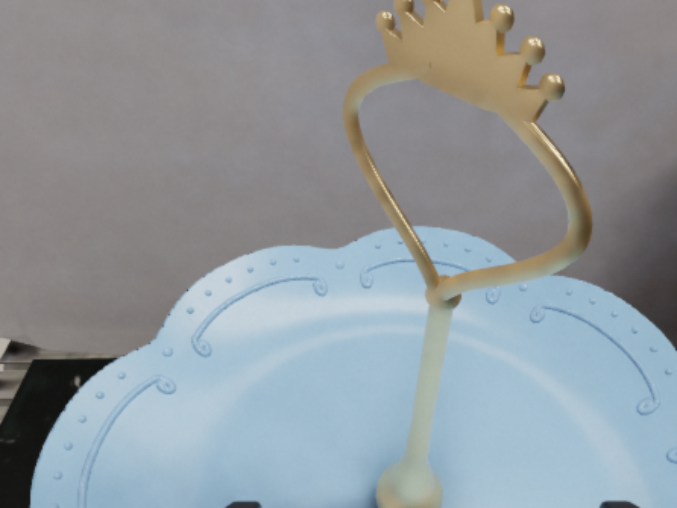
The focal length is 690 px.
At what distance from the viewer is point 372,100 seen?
1.133 feet

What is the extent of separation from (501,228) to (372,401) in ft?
0.765

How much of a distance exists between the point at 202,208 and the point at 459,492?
272mm

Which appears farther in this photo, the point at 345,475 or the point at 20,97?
the point at 20,97

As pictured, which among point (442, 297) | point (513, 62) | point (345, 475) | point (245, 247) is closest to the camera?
point (513, 62)

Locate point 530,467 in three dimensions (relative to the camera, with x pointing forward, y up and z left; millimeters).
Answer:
(163, -50, -45)

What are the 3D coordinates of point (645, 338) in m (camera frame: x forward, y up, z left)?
(0.177, -0.022, -0.081)

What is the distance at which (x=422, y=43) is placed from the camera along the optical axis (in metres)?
0.086

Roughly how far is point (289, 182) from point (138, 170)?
83 millimetres

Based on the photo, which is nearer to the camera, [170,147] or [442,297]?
[442,297]

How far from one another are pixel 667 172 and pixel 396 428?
26.7 centimetres

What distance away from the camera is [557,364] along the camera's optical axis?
0.182m

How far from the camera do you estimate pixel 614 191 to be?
370mm

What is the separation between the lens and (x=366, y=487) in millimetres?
160

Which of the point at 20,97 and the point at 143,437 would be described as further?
the point at 20,97

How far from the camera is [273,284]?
0.639 ft

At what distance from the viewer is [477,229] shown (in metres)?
0.389

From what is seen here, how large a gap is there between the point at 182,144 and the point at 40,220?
0.108 meters

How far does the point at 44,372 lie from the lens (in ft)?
1.514

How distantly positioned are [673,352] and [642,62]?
20.3cm

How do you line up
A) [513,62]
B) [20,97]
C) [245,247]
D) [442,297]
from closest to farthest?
[513,62] < [442,297] < [20,97] < [245,247]

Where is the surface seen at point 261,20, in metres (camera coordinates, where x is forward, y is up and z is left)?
(0.324, 0.111, 0.036)

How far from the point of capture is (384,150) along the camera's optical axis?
0.363 meters
